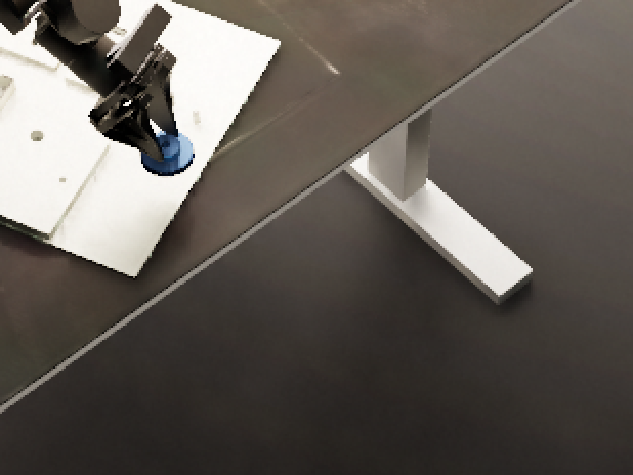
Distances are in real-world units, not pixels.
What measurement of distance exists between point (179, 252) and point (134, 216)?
0.072 metres

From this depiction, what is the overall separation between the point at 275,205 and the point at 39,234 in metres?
0.276

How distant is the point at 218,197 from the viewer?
287.7 cm

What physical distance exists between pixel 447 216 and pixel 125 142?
1039 mm

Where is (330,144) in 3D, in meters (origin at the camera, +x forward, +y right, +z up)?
(2.923, 0.017, 0.110)

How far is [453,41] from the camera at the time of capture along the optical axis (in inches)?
118.67

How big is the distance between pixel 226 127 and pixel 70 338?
0.340 m

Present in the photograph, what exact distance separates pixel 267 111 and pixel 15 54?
31.6cm

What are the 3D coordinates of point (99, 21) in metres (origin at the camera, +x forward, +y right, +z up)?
(2.656, -0.234, 0.233)

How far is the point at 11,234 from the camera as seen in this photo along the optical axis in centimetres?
284.4

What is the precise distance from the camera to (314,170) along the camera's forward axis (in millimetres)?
2900

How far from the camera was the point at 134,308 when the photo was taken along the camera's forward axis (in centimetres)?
278.7

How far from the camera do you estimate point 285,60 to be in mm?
2996

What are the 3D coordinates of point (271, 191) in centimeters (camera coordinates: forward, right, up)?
(288.2, -5.3, 5.4)

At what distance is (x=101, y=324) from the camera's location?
2774 millimetres

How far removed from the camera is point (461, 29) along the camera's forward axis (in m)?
3.025

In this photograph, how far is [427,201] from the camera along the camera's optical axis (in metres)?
3.759

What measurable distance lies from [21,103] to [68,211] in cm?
17.4
